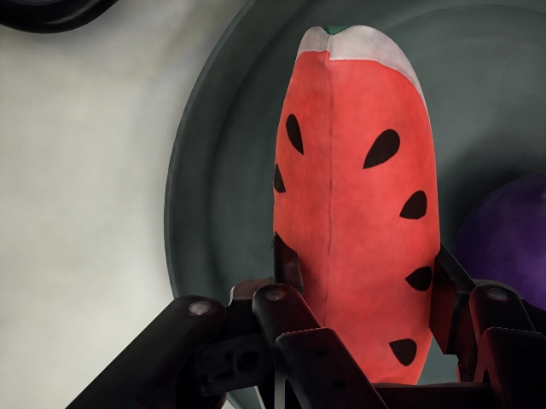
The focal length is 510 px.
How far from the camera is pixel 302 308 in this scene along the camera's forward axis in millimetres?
117

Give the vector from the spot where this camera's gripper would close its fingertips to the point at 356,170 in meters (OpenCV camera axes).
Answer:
(-0.005, -0.027, -0.038)

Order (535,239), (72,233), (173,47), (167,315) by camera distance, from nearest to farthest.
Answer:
(167,315) → (535,239) → (173,47) → (72,233)

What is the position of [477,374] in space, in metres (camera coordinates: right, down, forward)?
(0.044, 0.036, 0.109)

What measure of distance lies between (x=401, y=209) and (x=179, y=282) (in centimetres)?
9.7

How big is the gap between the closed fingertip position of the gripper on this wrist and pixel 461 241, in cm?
5.8

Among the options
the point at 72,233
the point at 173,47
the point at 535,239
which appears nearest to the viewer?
the point at 535,239

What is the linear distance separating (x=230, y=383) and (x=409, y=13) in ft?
0.508

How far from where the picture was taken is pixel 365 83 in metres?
0.127

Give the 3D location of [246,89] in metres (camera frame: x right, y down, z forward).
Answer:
(-0.010, -0.046, 0.205)

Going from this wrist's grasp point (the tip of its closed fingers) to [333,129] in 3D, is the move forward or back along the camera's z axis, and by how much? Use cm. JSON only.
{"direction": "back", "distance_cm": 4.1}

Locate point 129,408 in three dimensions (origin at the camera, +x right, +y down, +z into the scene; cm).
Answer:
(-2.4, 3.5, 8.6)

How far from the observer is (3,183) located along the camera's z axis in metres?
0.220

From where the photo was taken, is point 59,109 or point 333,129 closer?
point 333,129

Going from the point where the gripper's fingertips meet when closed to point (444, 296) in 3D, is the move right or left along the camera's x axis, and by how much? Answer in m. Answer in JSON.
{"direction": "right", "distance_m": 0.021}

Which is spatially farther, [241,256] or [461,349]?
[241,256]

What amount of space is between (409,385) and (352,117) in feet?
0.213

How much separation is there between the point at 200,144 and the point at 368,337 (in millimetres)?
95

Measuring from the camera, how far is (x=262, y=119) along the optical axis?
21.0 centimetres

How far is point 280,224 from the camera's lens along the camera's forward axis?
16.0cm

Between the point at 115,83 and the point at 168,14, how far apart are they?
3.5 centimetres

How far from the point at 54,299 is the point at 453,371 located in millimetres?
193

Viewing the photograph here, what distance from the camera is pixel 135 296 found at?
23.8 centimetres

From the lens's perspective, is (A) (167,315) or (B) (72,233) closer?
(A) (167,315)

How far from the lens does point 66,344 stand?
0.799ft

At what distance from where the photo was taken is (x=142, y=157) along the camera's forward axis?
21.9cm

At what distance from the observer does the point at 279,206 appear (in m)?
0.159
